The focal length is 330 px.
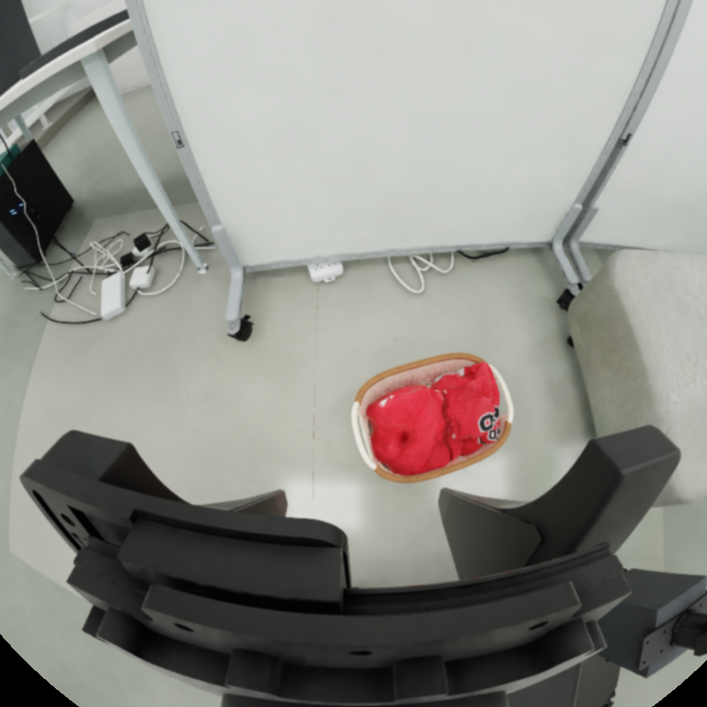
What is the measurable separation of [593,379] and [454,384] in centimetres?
35.9

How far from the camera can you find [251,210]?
2.238ft

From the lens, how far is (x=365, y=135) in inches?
21.09

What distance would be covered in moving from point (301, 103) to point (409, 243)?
48.4 centimetres

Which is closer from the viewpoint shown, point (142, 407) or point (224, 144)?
point (224, 144)

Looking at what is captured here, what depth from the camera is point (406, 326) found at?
0.86m

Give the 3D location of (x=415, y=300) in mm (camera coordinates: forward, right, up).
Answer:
(892, 169, 144)

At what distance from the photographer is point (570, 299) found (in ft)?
2.70

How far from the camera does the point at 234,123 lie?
1.555 ft

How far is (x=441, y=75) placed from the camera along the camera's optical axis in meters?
0.42

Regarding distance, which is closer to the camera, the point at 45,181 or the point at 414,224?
the point at 414,224

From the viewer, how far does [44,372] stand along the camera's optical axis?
824 mm

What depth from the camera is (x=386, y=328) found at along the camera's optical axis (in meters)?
0.86

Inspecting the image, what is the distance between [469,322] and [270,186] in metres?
0.61

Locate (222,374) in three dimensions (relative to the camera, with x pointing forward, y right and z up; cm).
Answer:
(82.3, -34.0, -5.9)

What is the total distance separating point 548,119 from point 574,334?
519 millimetres

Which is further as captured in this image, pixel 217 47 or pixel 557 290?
pixel 557 290
